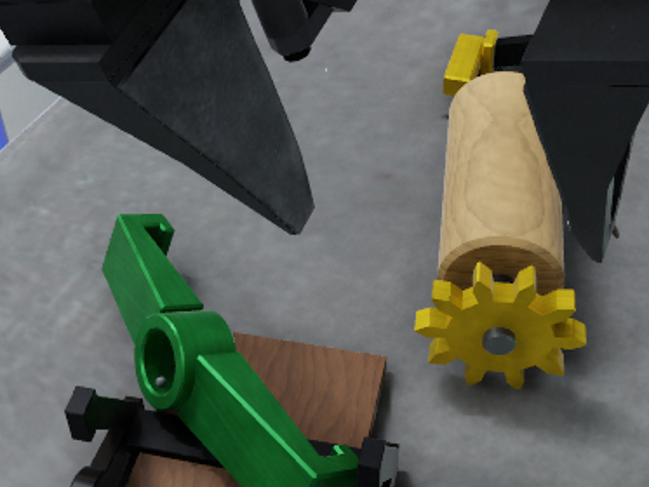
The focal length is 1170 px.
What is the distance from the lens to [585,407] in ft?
1.243

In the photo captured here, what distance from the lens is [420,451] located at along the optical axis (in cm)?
36.9

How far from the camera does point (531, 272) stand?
0.352 m

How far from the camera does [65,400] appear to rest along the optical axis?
385mm

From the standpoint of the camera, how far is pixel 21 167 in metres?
0.463

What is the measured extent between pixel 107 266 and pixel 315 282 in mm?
74

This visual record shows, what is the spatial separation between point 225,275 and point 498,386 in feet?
0.343

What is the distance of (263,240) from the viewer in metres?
0.432

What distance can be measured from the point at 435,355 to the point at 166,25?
0.167 m

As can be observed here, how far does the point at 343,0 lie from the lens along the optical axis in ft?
0.712

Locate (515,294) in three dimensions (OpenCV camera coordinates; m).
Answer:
(0.056, 0.015, 0.354)

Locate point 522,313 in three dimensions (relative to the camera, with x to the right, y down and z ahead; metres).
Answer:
(0.059, 0.021, 0.357)

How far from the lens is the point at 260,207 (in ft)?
0.917

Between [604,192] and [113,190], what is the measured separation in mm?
268
